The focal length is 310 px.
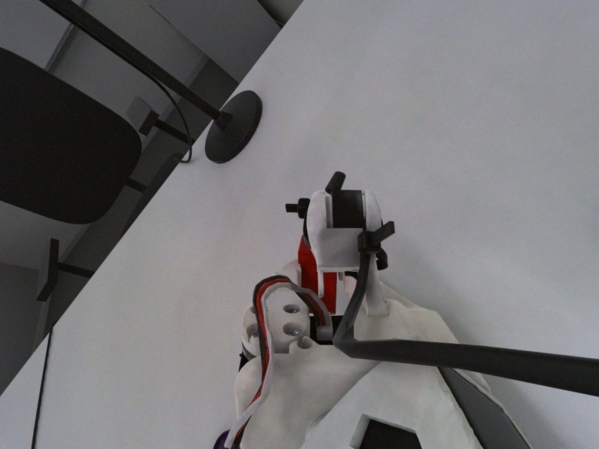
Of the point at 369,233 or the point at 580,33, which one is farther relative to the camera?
the point at 580,33

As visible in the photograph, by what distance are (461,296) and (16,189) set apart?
1388 millimetres

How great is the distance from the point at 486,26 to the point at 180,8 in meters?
1.835

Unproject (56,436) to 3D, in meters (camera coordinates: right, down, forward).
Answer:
(-0.347, 0.302, 0.444)

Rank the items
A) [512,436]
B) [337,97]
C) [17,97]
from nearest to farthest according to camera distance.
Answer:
[512,436] → [337,97] → [17,97]

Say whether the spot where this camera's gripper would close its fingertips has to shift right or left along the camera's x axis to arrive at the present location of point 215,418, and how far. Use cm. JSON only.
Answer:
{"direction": "left", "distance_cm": 7.9}

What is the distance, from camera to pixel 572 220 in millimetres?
158

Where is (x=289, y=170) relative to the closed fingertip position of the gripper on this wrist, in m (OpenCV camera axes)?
(-0.018, -0.077, 0.144)

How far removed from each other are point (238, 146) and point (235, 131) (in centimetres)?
2.4

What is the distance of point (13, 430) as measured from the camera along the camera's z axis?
0.565 m

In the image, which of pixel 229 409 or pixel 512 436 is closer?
pixel 512 436

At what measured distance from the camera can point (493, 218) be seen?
181mm

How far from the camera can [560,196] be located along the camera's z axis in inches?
6.47

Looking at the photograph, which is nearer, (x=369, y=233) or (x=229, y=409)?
(x=369, y=233)

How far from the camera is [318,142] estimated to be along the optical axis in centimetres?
30.7

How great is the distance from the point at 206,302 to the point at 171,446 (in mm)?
130

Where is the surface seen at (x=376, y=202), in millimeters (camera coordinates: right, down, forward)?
(26, -7, 104)

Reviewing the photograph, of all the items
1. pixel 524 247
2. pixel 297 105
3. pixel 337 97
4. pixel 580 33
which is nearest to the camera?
pixel 524 247

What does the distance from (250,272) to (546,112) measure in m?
0.254

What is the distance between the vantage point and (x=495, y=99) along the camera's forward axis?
8.11 inches

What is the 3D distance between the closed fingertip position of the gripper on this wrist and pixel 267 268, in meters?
0.121

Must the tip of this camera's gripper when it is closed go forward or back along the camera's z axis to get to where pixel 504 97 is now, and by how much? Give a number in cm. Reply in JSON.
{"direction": "forward", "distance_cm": 2.7}

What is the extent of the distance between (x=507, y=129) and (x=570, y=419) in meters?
0.156

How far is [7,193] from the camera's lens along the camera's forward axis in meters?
1.054

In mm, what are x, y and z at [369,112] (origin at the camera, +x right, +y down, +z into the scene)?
(63, -99, 276)

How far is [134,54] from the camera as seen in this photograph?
32.9cm

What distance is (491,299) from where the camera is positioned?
16.8cm
